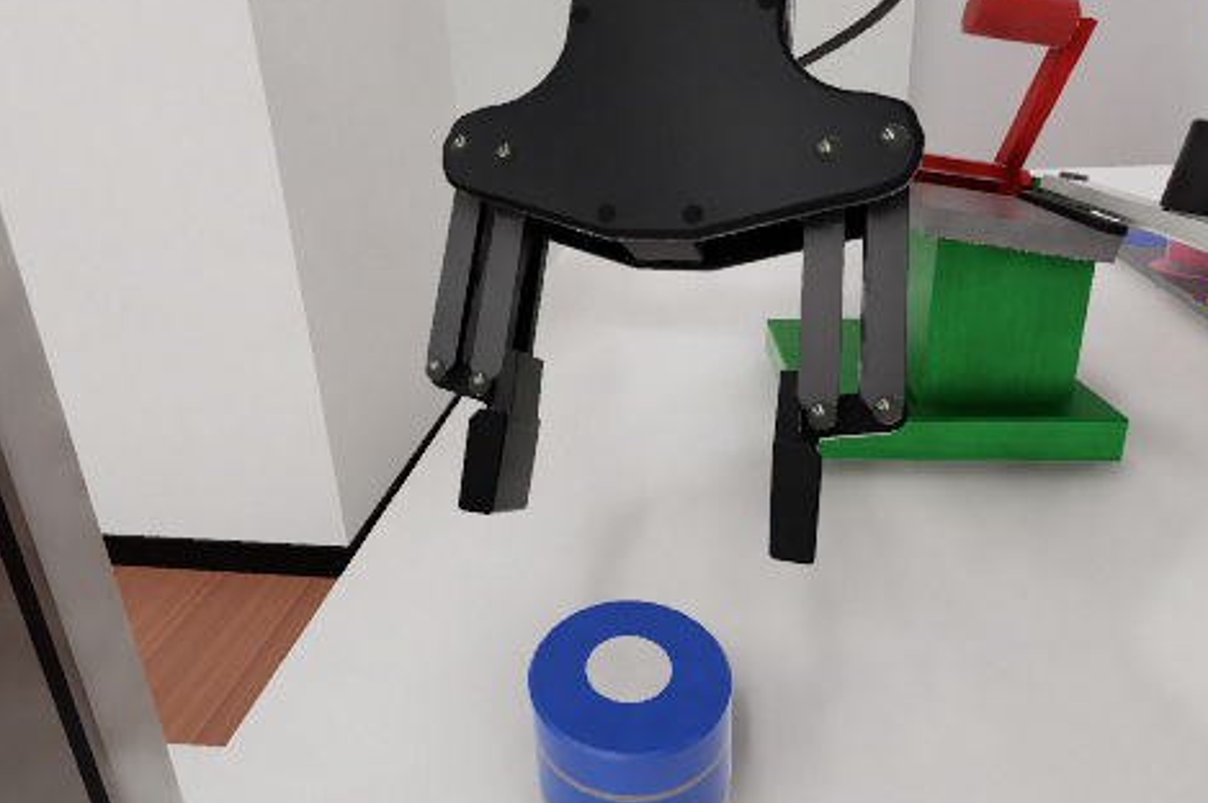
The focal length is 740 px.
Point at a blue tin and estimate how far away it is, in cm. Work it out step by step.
Pixel: (660, 706)
Edges: (533, 736), (731, 736)
Size in the image = 731 - 533 = 198 px
Real size ≈ 3.5 cm
Depth = focal length · real size / size in the image = 740 · 3.5 / 198 = 13.1 cm
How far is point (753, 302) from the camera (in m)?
0.420
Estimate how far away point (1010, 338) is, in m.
0.241
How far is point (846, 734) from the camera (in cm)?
15.4
